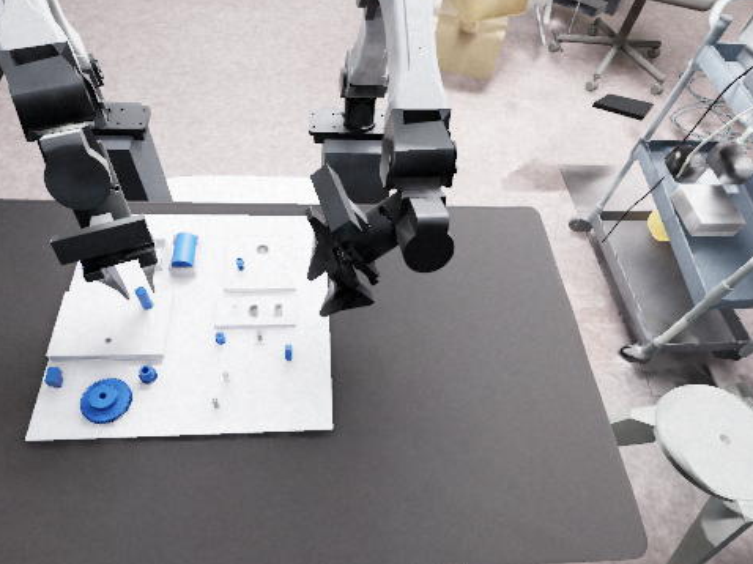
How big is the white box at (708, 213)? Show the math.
Actual size ≈ 17.9 cm
Edge pixels: (691, 184), (722, 236)
Apparent size = √((722 - 691)² + (236 - 184)²) = 61 px
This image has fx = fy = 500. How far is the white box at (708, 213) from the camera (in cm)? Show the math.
Distance from the camera = focal length × actual size / apparent size = 500 × 17.9 / 61 = 146.7 cm
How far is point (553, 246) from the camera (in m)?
1.932
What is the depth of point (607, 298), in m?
1.820
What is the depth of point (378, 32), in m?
0.697
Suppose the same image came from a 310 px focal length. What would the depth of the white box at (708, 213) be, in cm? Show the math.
Distance from the camera = focal length × actual size / apparent size = 310 × 17.9 / 61 = 91.0 cm
